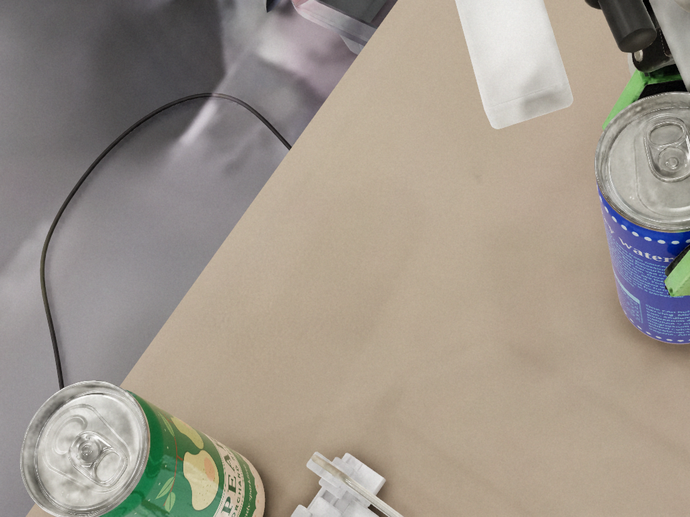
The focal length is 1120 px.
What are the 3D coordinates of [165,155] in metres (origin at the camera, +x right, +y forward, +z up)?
(-0.272, 1.704, 0.156)

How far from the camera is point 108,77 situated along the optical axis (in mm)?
1788

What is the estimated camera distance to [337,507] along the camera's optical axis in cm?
50.4

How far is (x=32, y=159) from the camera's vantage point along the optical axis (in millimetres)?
1770

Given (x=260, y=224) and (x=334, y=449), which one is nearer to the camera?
(x=334, y=449)

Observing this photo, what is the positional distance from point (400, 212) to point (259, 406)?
118 mm

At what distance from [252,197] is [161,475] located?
1.24 metres

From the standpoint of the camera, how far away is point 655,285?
0.42 m

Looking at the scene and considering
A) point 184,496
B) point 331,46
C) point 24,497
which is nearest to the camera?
point 184,496

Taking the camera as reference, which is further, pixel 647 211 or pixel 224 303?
pixel 224 303

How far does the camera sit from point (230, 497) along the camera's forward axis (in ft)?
1.55

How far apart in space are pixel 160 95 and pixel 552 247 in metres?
1.30

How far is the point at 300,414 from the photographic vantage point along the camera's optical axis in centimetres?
53.2

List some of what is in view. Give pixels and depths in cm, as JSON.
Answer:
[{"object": "white can rack", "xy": [348, 493], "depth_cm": 50.4}]

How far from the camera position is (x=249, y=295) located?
562 mm

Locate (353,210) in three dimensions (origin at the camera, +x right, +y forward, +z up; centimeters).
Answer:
(0.4, 56.3, 2.4)

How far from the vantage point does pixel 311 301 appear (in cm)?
55.1

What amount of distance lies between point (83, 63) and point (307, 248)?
1.35 m
